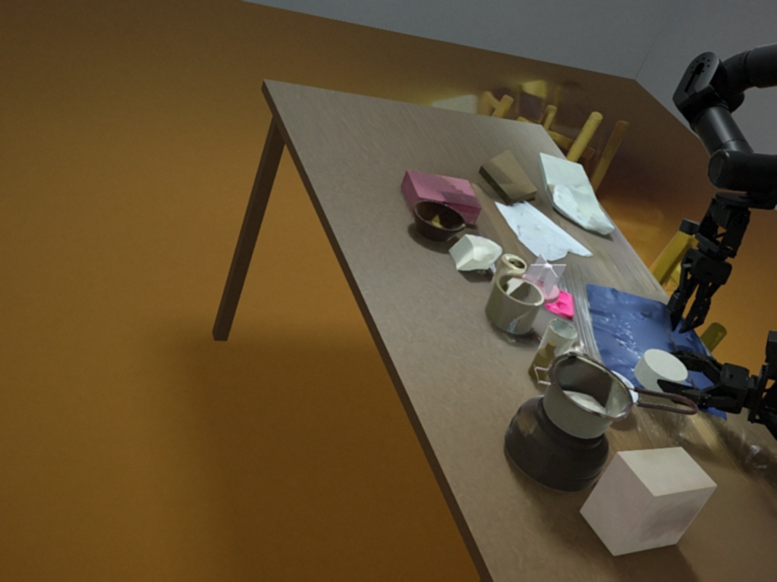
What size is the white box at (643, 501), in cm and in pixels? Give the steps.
True span ≈ 19.0 cm
Edge pixels: (609, 550), (682, 447)
Apparent span = √((682 - 609)² + (550 - 447)²) = 126 px
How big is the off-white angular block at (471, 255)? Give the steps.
True span ≈ 9.1 cm
Edge pixels: (458, 269), (488, 239)
Apparent span = √((488 - 458)² + (269 - 239)²) = 42 px
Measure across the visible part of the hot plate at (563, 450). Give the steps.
True span ≈ 15.6 cm
Edge pixels: (510, 422), (599, 474)
Apparent span = √((599 - 510)² + (474 - 422)²) = 103 px
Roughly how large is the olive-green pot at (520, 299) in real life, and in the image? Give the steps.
True span ≈ 9.8 cm
Edge pixels: (490, 292), (537, 314)
Apparent span = √((537 - 490)² + (314 - 292)²) = 52 px
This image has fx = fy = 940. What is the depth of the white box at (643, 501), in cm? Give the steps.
Depth = focal length × true span / apparent span = 940 × 19.0 / 126 = 141.7 cm
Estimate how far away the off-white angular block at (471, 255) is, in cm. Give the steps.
Depth = focal length × true span / apparent span = 940 × 9.1 / 42 = 203.7 cm
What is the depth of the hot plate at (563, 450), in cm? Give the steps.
Depth = focal length × true span / apparent span = 940 × 15.6 / 103 = 142.4 cm
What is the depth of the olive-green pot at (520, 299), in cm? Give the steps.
Depth = focal length × true span / apparent span = 940 × 9.8 / 52 = 177.2 cm
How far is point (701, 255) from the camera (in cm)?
184.3
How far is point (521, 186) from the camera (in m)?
2.265
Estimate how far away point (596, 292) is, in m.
1.997
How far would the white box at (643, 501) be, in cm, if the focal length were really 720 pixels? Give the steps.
Depth = focal length × true span / apparent span = 720 × 19.0 / 126 = 108.6 cm
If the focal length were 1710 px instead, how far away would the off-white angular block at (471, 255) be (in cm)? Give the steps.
Depth = focal length × true span / apparent span = 1710 × 9.1 / 42 = 370.5 cm
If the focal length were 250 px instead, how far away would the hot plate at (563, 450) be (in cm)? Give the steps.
Depth = focal length × true span / apparent span = 250 × 15.6 / 103 = 37.9 cm
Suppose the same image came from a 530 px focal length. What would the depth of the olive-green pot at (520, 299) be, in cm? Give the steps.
Depth = focal length × true span / apparent span = 530 × 9.8 / 52 = 99.9 cm
